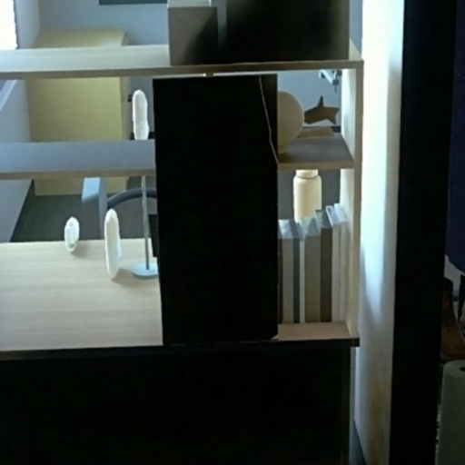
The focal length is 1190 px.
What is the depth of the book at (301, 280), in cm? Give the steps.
Real size ≈ 26.9 cm
Opposite edges: (299, 226), (303, 323)
Size in the image = √((303 - 299)² + (323 - 226)²) = 97 px
Distance from the camera = focal length × real size / size in the image = 1190 × 26.9 / 97 = 330.0 cm
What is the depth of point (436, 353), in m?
3.237
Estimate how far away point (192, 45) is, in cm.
292.9
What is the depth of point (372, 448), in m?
3.681
